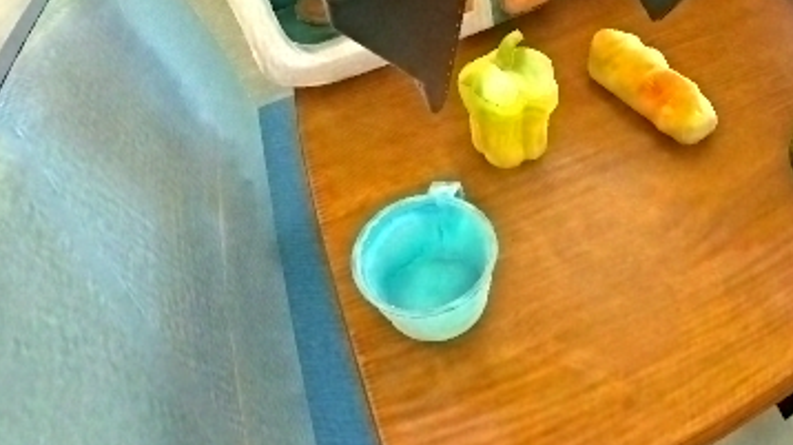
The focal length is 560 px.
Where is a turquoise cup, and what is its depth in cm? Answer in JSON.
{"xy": [397, 271], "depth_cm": 26.4}
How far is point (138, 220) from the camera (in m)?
0.304
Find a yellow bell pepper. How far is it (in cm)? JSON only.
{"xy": [510, 127], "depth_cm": 27.7}
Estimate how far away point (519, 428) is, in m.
0.204
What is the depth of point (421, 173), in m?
0.313
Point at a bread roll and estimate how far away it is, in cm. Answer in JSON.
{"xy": [612, 52], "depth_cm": 30.3}
